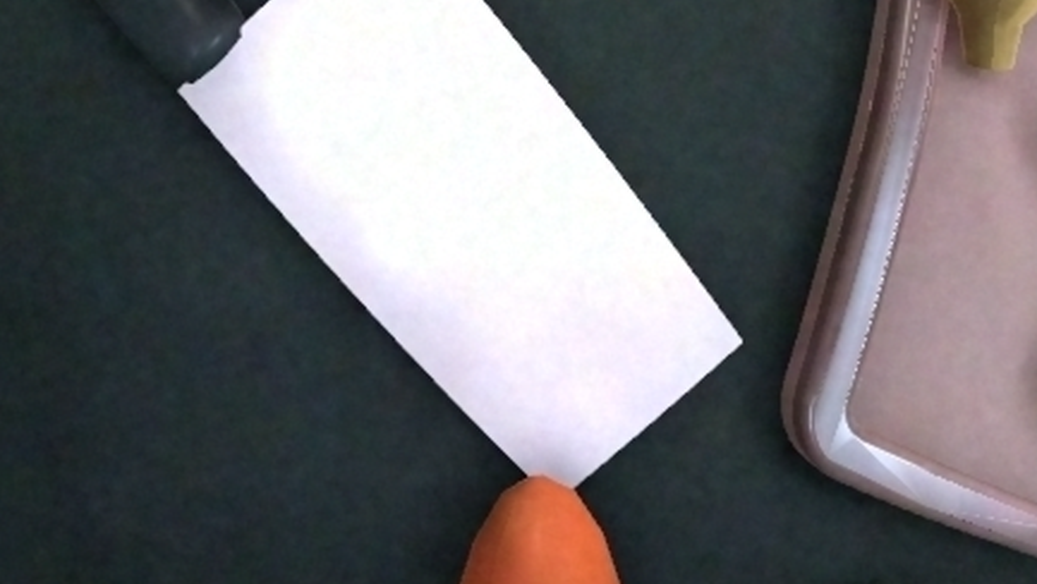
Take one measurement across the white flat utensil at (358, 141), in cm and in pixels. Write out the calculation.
Real size ≈ 5.1 cm
Edges: (280, 210), (497, 20)
Size in pixels = √((497 - 280)² + (210 - 20)²) = 288 px
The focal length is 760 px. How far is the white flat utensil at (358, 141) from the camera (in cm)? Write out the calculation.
Depth = focal length × real size / size in pixels = 760 × 5.1 / 288 = 13.5 cm
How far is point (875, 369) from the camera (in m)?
0.133
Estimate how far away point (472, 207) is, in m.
0.130
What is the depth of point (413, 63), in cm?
12.6
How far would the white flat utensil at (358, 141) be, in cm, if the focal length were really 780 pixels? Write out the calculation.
Depth = focal length × real size / size in pixels = 780 × 5.1 / 288 = 13.8 cm
